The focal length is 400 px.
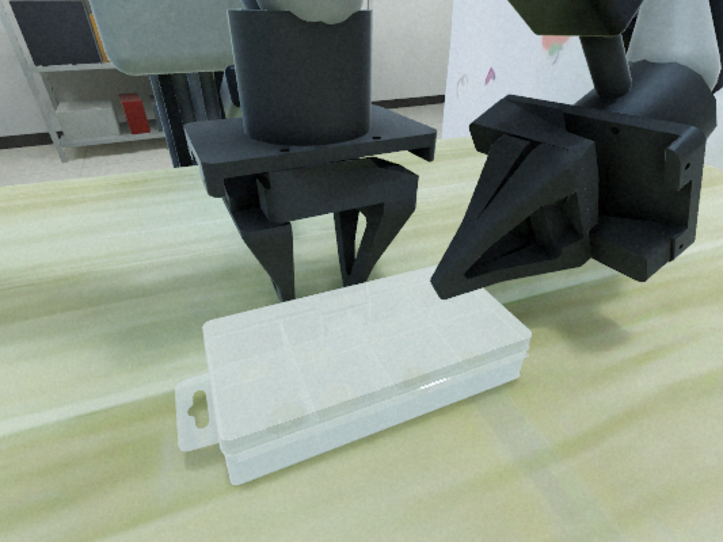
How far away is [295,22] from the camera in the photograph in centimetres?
13.5

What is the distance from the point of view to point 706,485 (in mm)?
153

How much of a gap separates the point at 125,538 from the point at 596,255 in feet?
0.756

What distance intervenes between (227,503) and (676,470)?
174mm

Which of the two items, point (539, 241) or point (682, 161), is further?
point (539, 241)

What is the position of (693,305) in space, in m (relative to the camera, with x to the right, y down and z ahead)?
(0.202, 0.021, 0.243)

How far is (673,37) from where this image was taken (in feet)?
0.598

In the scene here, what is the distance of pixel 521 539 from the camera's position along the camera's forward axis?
13.7 cm

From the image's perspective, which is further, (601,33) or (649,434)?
(649,434)

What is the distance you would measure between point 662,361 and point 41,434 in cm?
29.2

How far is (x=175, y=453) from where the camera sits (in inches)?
6.33

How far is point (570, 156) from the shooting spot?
6.42 inches

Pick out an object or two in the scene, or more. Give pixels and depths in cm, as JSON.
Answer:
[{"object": "clear plastic compartment box", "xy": [309, 347], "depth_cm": 17.0}]

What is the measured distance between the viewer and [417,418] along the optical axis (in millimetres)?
176

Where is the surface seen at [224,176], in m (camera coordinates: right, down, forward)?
(-0.050, -0.034, 0.144)

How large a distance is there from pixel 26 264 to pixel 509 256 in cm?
30.7

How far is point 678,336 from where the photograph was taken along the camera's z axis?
0.724 feet

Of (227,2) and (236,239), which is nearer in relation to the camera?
(236,239)
